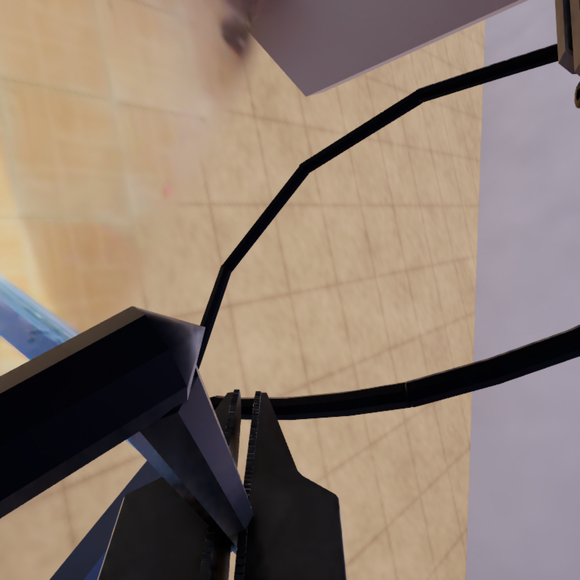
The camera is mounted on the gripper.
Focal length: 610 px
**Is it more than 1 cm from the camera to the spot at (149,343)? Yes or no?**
Yes.

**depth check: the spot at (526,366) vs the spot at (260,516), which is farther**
The spot at (526,366).

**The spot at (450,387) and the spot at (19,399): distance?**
Around 11.3 cm.

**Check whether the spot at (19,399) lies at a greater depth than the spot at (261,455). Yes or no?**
No.

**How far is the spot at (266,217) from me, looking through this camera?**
Around 27.8 cm.

